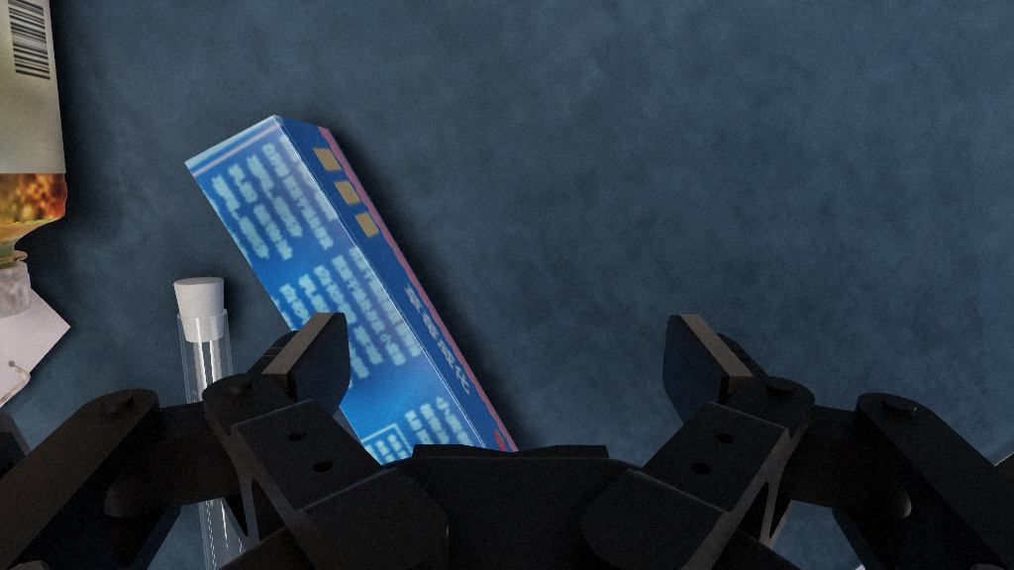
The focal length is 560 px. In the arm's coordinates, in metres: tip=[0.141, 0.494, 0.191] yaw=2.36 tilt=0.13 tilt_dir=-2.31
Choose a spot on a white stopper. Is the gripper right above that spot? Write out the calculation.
White stopper: at (188, 297)
Going straight down, the gripper lands at: (506, 271)
Offset right in the picture ≈ -0.140 m
Offset up in the picture ≈ -0.009 m
Picture right, in the arm's axes = (cos(yaw), sin(yaw)) = (cos(2.36), sin(2.36)) = (-0.710, 0.704)
Picture up, in the arm's axes = (-sin(yaw), cos(yaw)) = (-0.704, -0.710)
Move = offset right × picture right + offset up × picture up = -0.140 × (-0.710, 0.704) + (-0.009) × (-0.704, -0.710) = (0.106, -0.092) m
New position = tip + move = (0.141, 0.494) + (0.106, -0.092) = (0.247, 0.402) m
Length of the move = √(0.106² + (-0.092)²) = 0.140 m
Lined up (within 0.02 m)? 0.140 ≥ 0.02, so no
